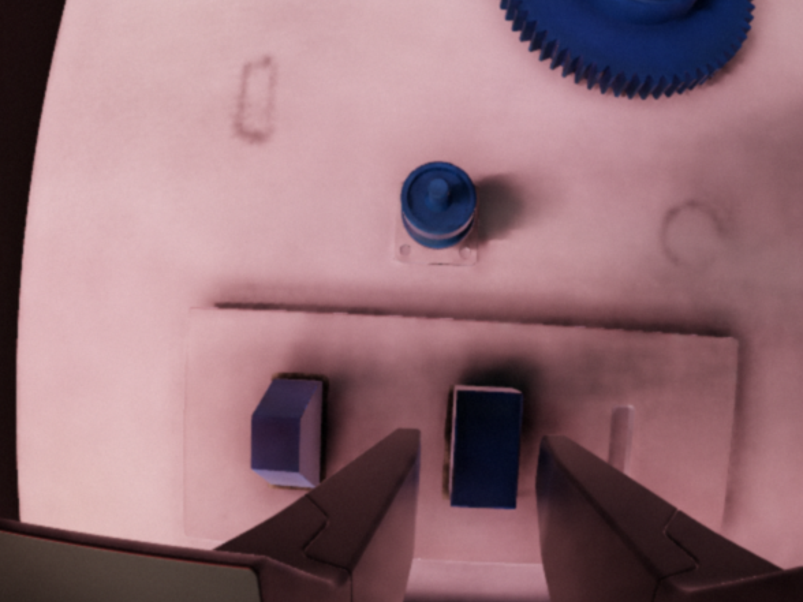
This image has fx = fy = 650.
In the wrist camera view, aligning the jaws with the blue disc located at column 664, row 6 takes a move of thirty-nine millimetres right and eighty-four millimetres up.
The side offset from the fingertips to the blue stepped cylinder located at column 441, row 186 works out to seven millimetres left.
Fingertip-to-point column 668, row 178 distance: seventy-eight millimetres.
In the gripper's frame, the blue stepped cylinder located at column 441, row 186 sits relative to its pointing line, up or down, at forty-six millimetres up.
